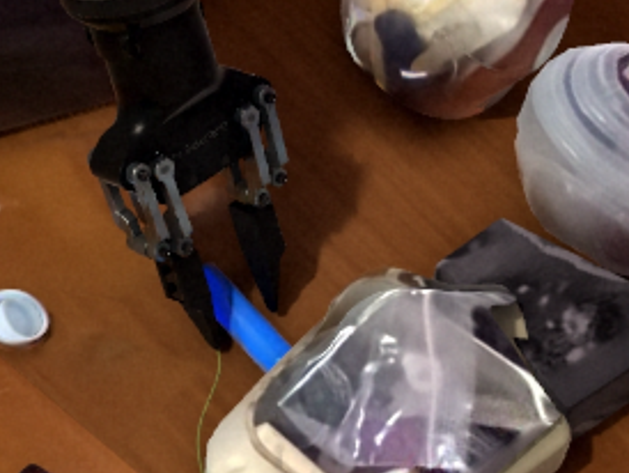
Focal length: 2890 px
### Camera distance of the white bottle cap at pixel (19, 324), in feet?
5

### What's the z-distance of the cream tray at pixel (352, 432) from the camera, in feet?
4

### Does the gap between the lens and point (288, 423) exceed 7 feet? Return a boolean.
False

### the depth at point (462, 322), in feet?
4

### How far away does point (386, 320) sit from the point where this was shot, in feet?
4

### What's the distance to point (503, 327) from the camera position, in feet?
5

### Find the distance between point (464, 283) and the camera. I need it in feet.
5

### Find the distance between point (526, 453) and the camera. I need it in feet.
4

